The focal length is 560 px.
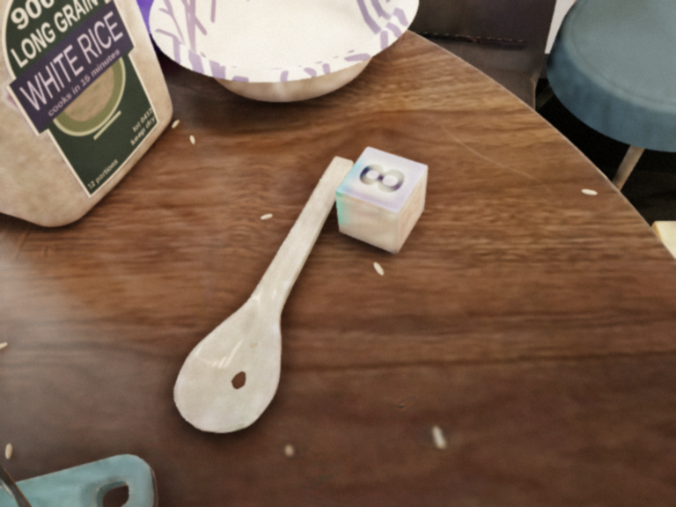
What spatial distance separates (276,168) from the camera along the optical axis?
28.4 centimetres

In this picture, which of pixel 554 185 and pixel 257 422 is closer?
pixel 257 422

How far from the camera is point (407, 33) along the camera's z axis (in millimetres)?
345

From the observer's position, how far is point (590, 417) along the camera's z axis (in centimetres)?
20.2

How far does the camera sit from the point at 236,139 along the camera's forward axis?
0.980ft

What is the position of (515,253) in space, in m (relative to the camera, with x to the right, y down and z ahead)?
(0.078, 0.000, 0.246)

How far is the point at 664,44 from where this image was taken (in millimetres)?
1316

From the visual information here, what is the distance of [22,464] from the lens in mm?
205

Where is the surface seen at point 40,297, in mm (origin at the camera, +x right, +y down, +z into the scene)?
(-131, 20, 247)

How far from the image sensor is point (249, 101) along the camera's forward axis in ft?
1.04

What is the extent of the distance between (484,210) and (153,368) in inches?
6.30

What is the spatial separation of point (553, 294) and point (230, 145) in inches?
6.91

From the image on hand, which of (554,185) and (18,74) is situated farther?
(554,185)

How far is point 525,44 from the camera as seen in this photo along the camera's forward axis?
1.35 meters

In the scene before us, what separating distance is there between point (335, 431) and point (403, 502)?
3.3cm

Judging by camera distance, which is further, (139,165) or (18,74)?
(139,165)

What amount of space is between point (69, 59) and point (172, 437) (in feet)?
0.52
